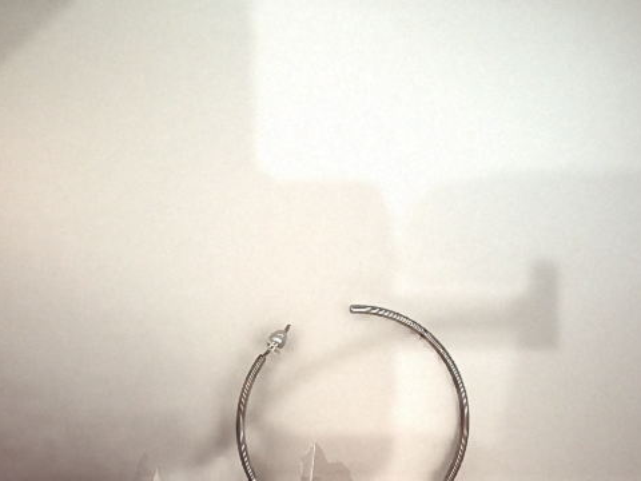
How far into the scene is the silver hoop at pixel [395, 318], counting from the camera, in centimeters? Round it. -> 13 centimeters.
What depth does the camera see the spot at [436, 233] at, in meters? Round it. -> 0.13 meters.
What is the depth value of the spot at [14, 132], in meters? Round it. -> 0.13 meters.
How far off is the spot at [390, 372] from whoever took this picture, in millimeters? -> 134 millimeters.
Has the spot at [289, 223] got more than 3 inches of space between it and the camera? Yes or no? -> Yes.
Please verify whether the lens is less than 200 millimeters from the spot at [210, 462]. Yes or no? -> Yes.
